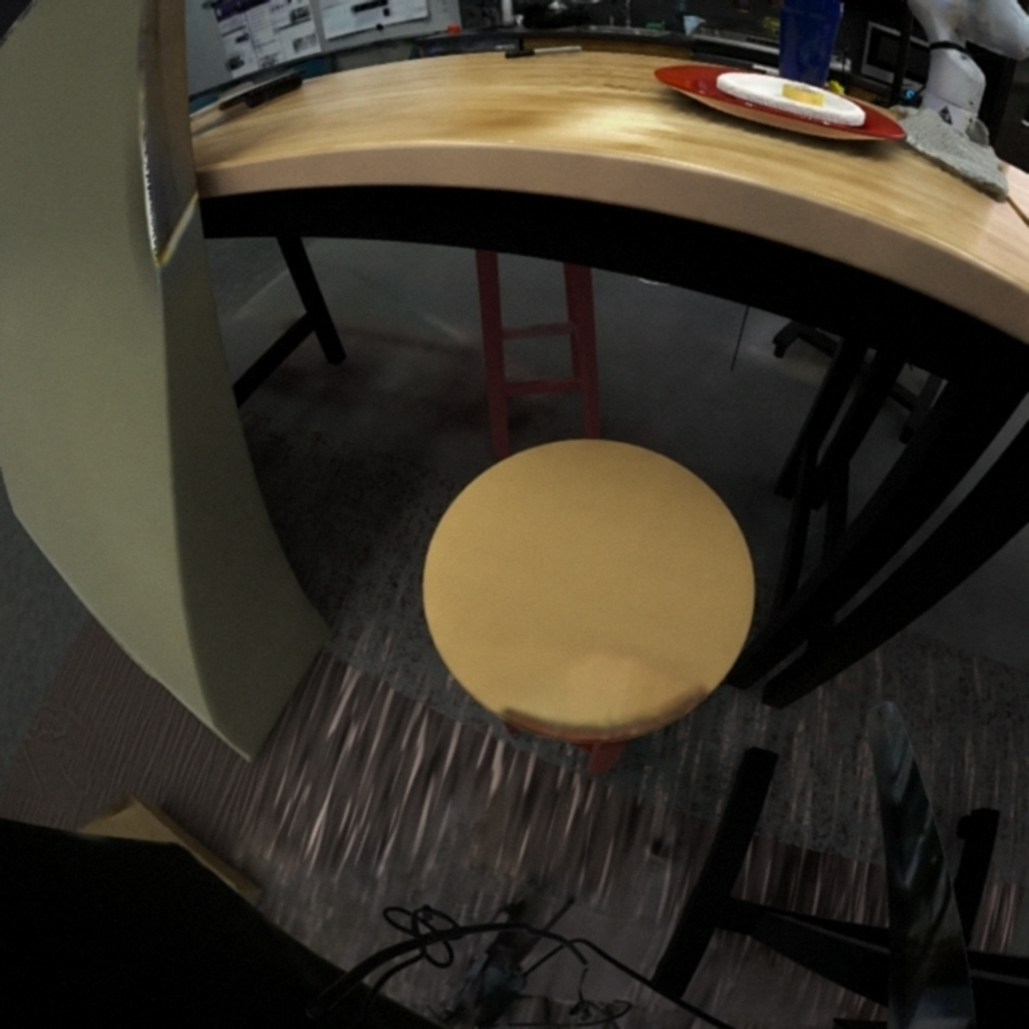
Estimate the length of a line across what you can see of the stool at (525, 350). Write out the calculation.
Actual span ≈ 24.1 cm
Edge pixels: (485, 354), (595, 345)
Span in pixels = √((595 − 485)² + (354 − 345)²) = 110 px
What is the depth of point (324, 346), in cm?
158.3
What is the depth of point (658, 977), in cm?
60.6
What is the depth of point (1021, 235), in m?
0.242
